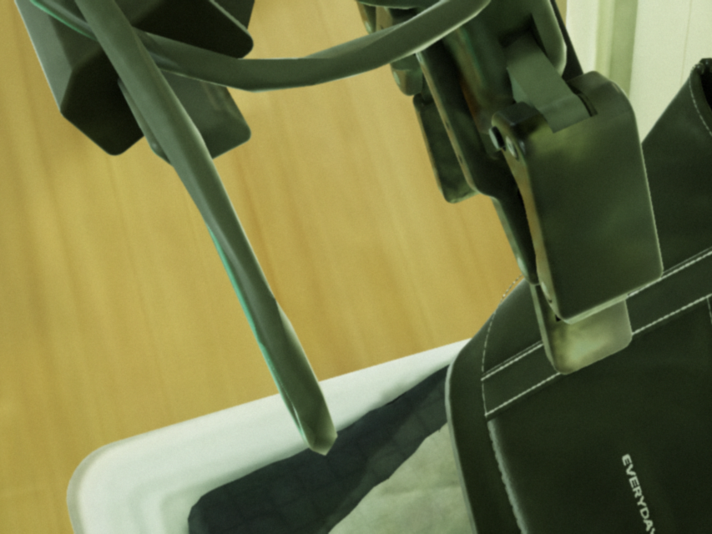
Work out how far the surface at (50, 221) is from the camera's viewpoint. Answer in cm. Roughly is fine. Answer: 191
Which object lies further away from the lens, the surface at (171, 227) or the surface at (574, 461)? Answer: surface at (171, 227)
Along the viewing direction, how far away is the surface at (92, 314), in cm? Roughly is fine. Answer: 184
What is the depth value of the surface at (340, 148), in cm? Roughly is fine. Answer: 194
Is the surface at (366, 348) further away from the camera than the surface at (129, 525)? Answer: Yes
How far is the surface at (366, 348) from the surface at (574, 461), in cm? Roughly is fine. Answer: 51
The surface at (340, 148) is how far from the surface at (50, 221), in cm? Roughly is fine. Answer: 27
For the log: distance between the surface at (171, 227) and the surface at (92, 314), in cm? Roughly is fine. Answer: 11
